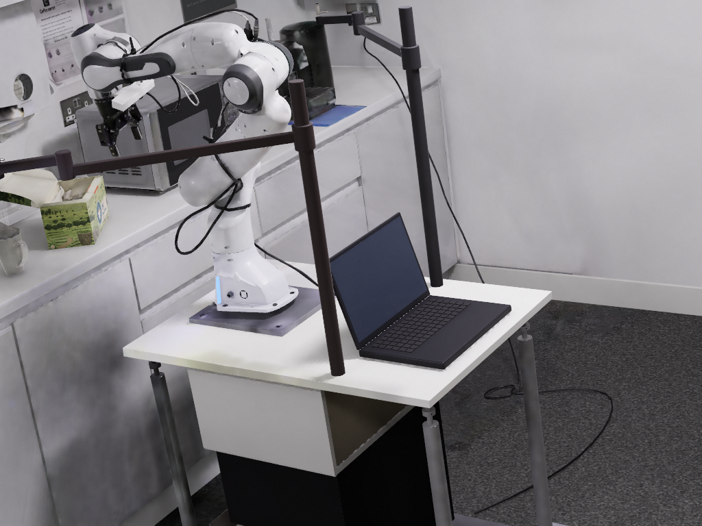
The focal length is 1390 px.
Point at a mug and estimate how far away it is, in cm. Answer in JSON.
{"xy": [18, 251], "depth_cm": 363.4}
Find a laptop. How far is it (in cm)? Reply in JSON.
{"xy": [434, 329], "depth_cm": 328.6}
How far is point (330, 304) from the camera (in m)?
3.108
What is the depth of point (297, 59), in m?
4.730
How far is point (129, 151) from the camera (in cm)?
413.4
